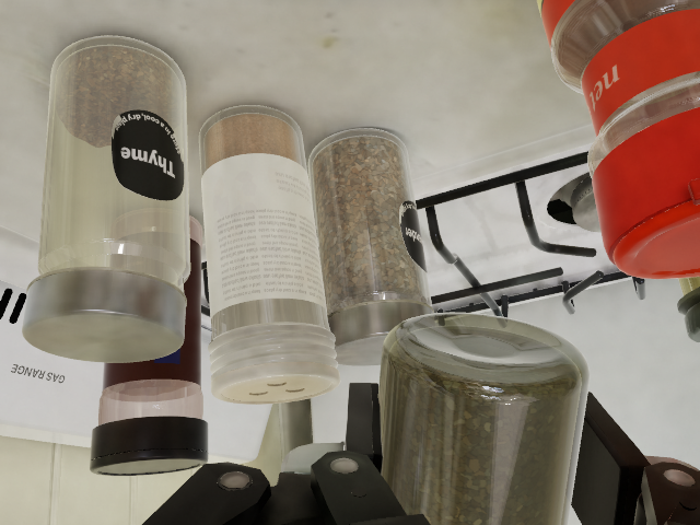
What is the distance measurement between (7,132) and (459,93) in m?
0.177

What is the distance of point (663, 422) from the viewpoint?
1.967ft

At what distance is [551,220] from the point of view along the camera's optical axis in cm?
53.1

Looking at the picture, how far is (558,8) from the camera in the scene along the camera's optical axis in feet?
0.532

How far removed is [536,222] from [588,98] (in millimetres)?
388

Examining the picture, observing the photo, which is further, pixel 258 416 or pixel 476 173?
pixel 258 416

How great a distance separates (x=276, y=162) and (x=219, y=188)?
0.023m

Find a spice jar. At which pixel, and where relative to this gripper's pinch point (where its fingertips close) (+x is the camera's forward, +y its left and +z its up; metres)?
[136,178], offset (0.033, 0.091, 0.063)

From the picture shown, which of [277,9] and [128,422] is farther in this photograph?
[128,422]

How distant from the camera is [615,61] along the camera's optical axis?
0.150 m

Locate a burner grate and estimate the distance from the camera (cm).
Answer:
(562, 163), 40.7 cm

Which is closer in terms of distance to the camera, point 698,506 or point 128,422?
point 698,506

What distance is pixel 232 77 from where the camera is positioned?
0.246 metres

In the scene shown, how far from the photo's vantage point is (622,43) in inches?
5.87

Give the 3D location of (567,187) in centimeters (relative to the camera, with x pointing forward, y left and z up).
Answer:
(50.2, -16.0, 5.5)

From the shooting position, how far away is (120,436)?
280mm

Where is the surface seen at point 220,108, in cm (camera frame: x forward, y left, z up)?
(26.2, 5.0, 5.9)

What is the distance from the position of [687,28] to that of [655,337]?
1.767 ft

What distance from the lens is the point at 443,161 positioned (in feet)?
1.040
